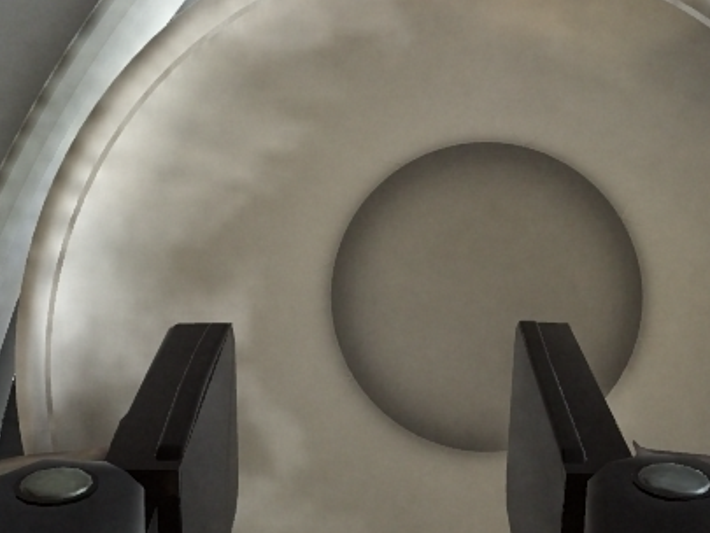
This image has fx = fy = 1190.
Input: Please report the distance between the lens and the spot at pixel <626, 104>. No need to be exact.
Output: roughly 0.16 metres
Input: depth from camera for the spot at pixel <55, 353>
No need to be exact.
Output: roughly 0.12 metres
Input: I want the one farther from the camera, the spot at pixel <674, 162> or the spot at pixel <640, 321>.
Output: the spot at pixel <640, 321>
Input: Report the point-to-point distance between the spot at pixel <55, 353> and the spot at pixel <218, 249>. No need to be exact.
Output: roughly 0.05 metres
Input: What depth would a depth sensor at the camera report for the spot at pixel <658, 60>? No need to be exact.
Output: roughly 0.13 metres
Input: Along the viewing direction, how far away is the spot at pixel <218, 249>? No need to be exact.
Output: roughly 0.16 metres
